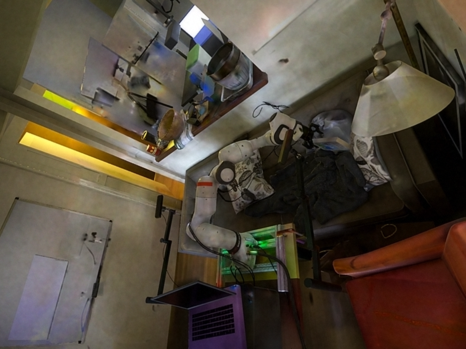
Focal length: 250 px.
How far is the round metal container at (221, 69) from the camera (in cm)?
145.6
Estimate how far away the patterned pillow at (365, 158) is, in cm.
128.8
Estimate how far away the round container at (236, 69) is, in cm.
152.9
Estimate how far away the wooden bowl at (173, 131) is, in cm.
199.2
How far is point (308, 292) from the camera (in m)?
1.932
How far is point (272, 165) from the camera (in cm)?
204.1
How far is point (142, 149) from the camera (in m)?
2.293
